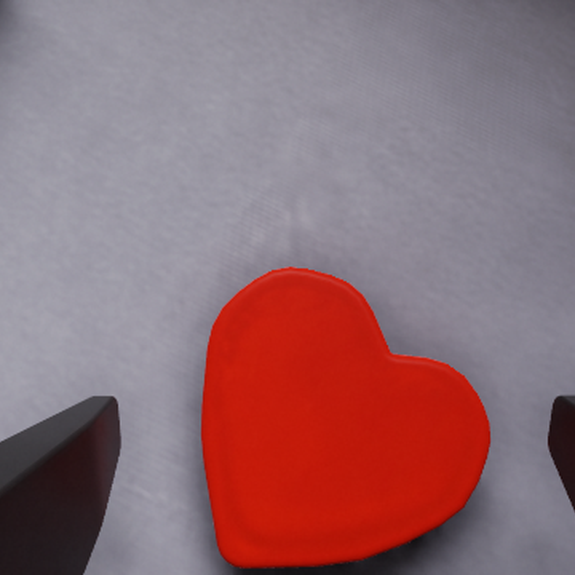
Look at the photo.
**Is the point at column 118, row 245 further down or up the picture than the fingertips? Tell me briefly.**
In the picture, the point at column 118, row 245 appears further up.

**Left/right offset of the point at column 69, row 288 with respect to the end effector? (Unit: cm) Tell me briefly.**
Should be 5.5 centimetres left.

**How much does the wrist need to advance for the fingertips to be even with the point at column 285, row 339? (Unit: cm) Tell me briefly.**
Close to 1.4 centimetres.

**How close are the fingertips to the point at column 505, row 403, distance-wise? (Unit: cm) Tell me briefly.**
The gap is 4.5 centimetres.

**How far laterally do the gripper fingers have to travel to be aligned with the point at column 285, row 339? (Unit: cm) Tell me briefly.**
From here, 0.8 centimetres left.

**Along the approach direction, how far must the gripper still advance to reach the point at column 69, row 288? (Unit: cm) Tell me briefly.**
Looks like 3.4 centimetres.

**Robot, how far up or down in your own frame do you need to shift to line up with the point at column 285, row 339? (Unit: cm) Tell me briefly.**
1.0 centimetres up in the tool frame.

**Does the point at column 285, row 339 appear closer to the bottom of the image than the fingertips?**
No.

